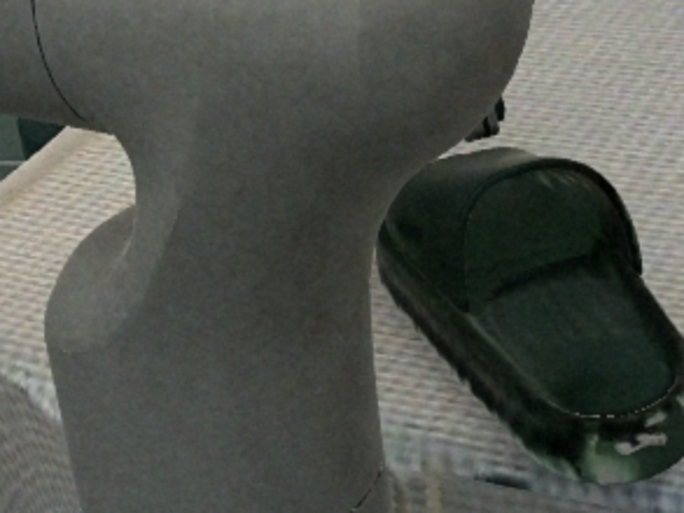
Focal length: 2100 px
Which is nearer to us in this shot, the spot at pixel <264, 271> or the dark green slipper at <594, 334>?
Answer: The spot at pixel <264, 271>
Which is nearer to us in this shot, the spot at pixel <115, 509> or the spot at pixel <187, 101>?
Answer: The spot at pixel <187, 101>
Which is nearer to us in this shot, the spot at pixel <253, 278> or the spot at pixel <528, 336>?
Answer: The spot at pixel <253, 278>
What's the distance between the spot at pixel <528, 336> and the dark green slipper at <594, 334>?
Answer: 3.2 cm
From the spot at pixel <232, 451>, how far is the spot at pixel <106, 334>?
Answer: 5.7 cm
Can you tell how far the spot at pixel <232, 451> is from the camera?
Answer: 68.3 cm
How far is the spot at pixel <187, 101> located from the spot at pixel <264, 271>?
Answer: 6.8 cm
